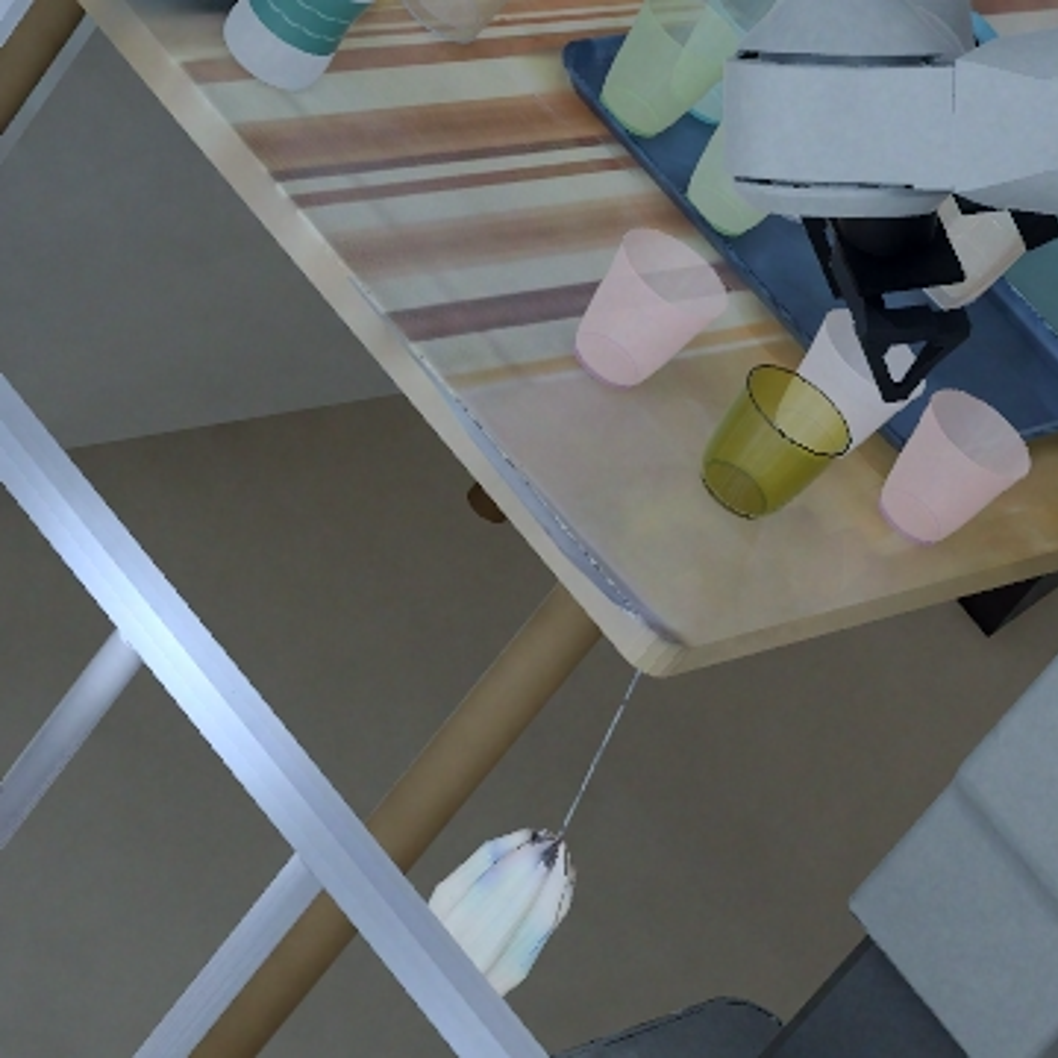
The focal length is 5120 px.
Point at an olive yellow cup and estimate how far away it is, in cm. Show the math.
Pixel: (789, 436)
Opposite edges: (712, 496), (819, 389)
Span in pixels = √((819 − 712)² + (496 − 389)²) = 151 px
True span ≈ 9.2 cm
Distance = focal length × true span / span in pixels = 5120 × 9.2 / 151 = 311.9 cm
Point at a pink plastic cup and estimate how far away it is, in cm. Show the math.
Pixel: (662, 304)
Opposite edges: (576, 357), (696, 255)
Span in pixels = √((696 − 576)² + (357 − 255)²) = 157 px
True span ≈ 9.4 cm
Distance = focal length × true span / span in pixels = 5120 × 9.4 / 157 = 306.5 cm
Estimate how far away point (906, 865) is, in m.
3.085
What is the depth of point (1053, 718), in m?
3.004
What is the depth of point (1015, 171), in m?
2.439
